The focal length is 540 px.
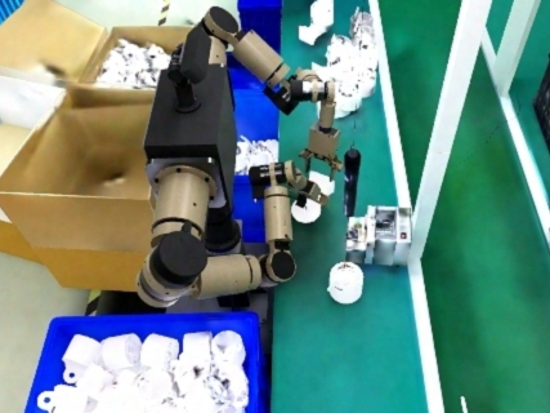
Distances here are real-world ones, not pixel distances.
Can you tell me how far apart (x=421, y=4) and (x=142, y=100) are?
4.505 ft

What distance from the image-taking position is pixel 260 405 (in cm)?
172.2

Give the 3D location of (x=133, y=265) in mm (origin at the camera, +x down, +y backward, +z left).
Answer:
(252, -2331, 608)

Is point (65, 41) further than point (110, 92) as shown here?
Yes

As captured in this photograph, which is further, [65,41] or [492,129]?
[65,41]

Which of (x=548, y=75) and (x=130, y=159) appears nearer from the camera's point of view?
(x=548, y=75)

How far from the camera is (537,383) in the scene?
4.668 feet

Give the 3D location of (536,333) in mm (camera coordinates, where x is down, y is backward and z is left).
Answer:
(361, -1508, -744)

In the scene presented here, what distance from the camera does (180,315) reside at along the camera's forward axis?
1668 mm

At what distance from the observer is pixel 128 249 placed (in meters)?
2.233

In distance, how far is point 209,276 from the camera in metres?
1.254

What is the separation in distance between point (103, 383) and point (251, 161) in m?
1.120

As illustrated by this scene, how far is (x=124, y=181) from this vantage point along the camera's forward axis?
247.8 cm

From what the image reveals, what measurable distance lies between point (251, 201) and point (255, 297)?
0.375 m

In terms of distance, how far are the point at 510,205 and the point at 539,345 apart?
49.4cm

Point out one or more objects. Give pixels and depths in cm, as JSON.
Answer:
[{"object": "light grey support post", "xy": [478, 13], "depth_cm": 99.3}, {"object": "silver screw feeder machine", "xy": [383, 247], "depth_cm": 156.7}]

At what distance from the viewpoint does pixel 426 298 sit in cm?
159.8

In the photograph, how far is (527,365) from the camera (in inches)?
57.26
